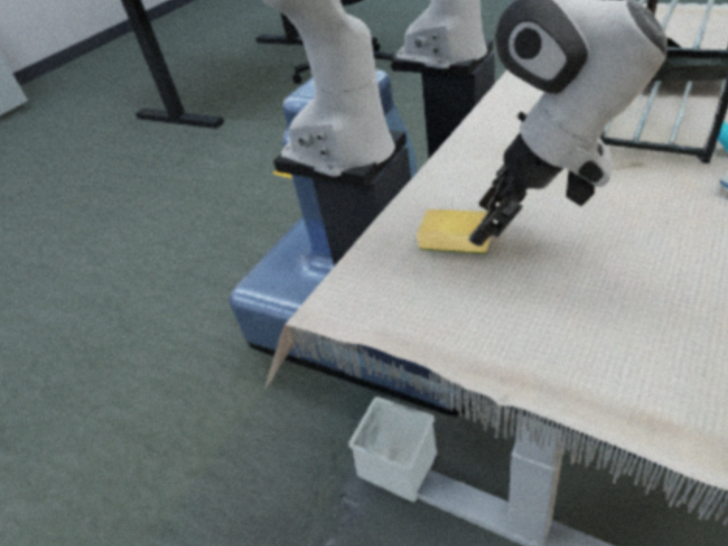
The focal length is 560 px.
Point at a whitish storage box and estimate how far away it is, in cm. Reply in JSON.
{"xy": [392, 427], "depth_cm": 142.3}
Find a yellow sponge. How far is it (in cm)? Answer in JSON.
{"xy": [442, 231], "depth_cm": 82.8}
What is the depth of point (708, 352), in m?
0.648
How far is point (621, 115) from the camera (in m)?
1.082
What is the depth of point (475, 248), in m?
0.821
